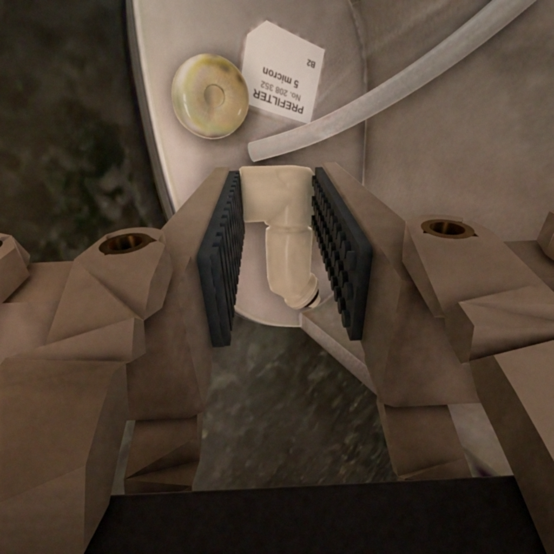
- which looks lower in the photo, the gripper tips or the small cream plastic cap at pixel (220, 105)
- In the photo, the gripper tips appear lower than the small cream plastic cap at pixel (220, 105).
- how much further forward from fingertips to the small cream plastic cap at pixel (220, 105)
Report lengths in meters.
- Around 0.010 m forward.
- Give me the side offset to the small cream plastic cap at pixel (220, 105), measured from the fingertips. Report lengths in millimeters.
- 16 mm left, more or less.
